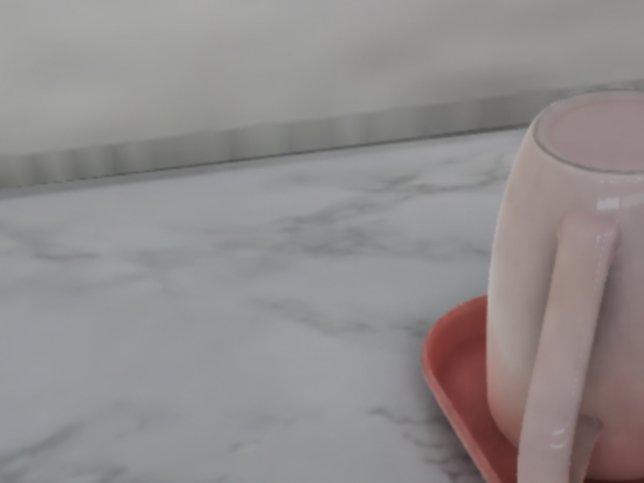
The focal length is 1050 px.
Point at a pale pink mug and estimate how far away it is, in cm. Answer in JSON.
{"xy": [633, 180], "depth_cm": 27.8}
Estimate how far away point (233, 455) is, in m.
0.356
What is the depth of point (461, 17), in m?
0.520
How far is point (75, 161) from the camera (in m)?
0.542
